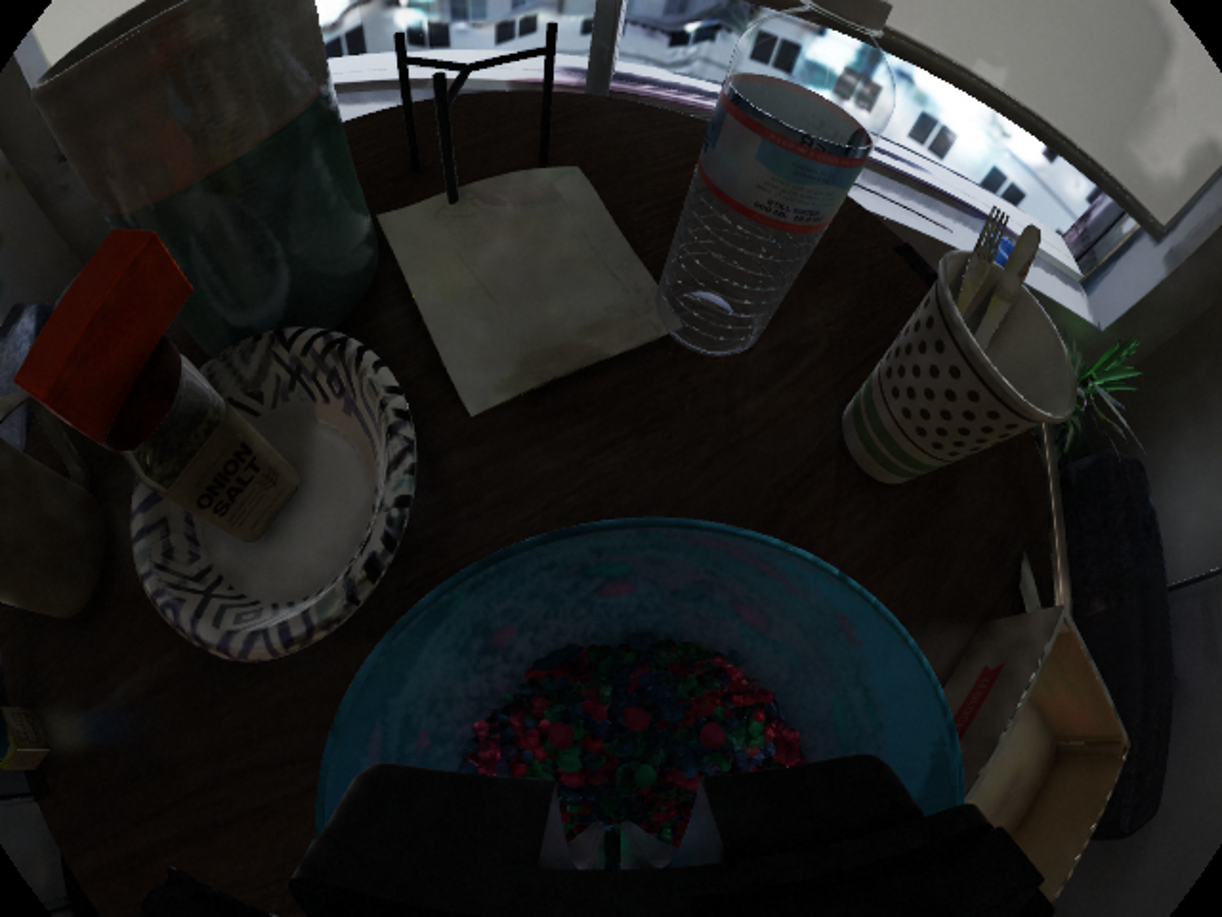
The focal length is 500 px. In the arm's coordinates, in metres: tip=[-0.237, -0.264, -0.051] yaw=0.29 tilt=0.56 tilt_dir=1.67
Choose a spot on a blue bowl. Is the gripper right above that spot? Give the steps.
Blue bowl: at (535, 598)
Where the gripper would land: (603, 814)
Gap right in the picture ≈ -0.023 m
Gap up in the picture ≈ 0.073 m
Picture right, in the arm's axes = (cos(yaw), sin(yaw)) = (cos(0.29), sin(0.29)) = (0.958, 0.286)
Picture up, in the arm's axes = (-sin(yaw), cos(yaw)) = (-0.286, 0.958)
Move = gap right × picture right + gap up × picture up = -0.023 × (0.958, 0.286) + 0.073 × (-0.286, 0.958) = (-0.043, 0.063) m
New position = tip + move = (-0.237, -0.264) + (-0.043, 0.063) = (-0.280, -0.201) m
Distance to move = √((-0.043)² + 0.063²) = 0.076 m
Lined up (within 0.02 m)? 0.076 ≥ 0.02, so no
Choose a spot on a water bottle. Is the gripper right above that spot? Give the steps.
Water bottle: at (774, 115)
Where the gripper would land: (603, 814)
Gap right in the picture ≈ 0.045 m
Gap up in the picture ≈ 0.214 m
Picture right, in the arm's axes = (cos(yaw), sin(yaw)) = (cos(0.29), sin(0.29)) = (0.958, 0.286)
Picture up, in the arm's axes = (-sin(yaw), cos(yaw)) = (-0.286, 0.958)
Move = gap right × picture right + gap up × picture up = 0.045 × (0.958, 0.286) + 0.214 × (-0.286, 0.958) = (-0.018, 0.218) m
New position = tip + move = (-0.237, -0.264) + (-0.018, 0.218) = (-0.255, -0.046) m
Distance to move = √((-0.018)² + 0.218²) = 0.219 m
Lined up (within 0.02 m)? 0.219 ≥ 0.02, so no
